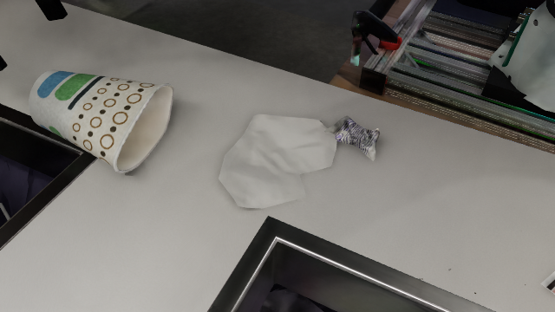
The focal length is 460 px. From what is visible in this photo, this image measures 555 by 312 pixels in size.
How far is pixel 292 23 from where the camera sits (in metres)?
2.243

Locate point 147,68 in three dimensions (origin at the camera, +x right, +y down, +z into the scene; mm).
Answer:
(-157, -105, 553)

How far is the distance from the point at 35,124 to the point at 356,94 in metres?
0.352

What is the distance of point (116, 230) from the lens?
0.395m

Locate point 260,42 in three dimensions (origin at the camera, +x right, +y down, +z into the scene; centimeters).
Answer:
(-7.9, -53.1, 212.9)

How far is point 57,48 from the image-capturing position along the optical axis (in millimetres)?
579

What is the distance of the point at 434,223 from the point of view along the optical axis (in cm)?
40.7

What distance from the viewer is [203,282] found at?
364 mm

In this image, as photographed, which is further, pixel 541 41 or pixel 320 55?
pixel 320 55

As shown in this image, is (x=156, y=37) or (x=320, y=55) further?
(x=320, y=55)

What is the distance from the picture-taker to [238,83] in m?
0.537

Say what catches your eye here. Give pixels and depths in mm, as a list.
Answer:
- white crumpled paper [270, 155]: 450 mm
- cup [109, 126]: 414 mm
- crumpled printed wrapper [362, 134]: 456 mm

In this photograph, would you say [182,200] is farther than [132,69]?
No

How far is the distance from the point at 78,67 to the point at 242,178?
0.909 feet

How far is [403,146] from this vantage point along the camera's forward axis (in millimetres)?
471

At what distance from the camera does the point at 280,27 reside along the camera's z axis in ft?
7.281

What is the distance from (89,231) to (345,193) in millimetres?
230

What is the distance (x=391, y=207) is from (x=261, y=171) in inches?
4.92
